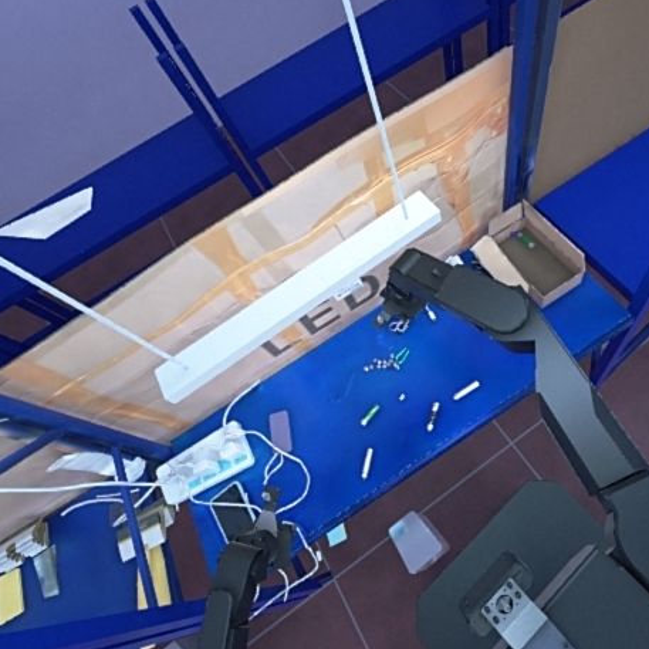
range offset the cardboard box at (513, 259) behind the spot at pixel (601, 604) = 600mm.
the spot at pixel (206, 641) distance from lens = 808mm.
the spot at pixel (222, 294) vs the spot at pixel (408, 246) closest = The spot at pixel (222, 294).
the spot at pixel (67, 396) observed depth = 1003mm.
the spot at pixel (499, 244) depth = 1209mm.
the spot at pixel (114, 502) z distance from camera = 1308mm.
